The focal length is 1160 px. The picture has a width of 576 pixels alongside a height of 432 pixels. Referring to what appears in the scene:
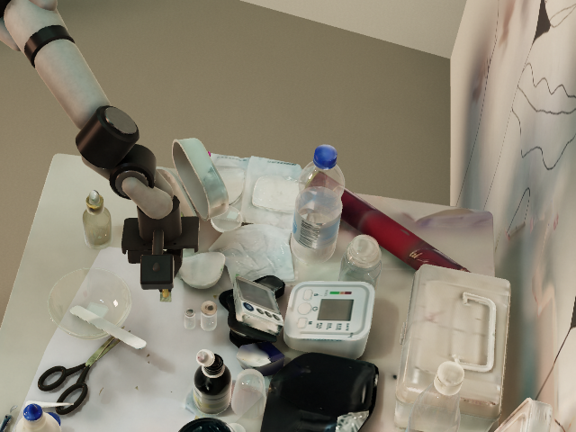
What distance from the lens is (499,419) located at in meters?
1.893

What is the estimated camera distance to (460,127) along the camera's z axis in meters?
2.815

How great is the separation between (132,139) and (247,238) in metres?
0.360

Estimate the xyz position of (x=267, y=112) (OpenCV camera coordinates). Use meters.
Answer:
(-0.052, -0.262, 2.966)

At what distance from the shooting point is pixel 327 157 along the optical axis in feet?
5.228

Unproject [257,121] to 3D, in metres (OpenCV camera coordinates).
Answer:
(-0.076, -0.238, 2.944)

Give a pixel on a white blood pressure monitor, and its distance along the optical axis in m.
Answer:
(344, 328), 1.622 m

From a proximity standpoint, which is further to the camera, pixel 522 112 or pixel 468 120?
pixel 468 120

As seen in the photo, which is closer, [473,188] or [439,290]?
[439,290]

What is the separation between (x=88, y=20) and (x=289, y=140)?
67.6 cm

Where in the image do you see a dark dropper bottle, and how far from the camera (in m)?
(210, 388), 1.531 m

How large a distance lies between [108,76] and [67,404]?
1.586 metres

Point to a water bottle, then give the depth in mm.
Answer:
(321, 242), 1703 mm

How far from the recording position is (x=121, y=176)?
1479 mm

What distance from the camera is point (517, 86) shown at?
2.155 m

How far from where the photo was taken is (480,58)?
2652 millimetres

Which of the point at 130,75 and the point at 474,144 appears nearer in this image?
the point at 474,144

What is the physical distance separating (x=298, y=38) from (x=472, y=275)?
1.638 m

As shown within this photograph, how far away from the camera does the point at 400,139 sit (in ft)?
9.647

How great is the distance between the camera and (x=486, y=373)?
1529mm
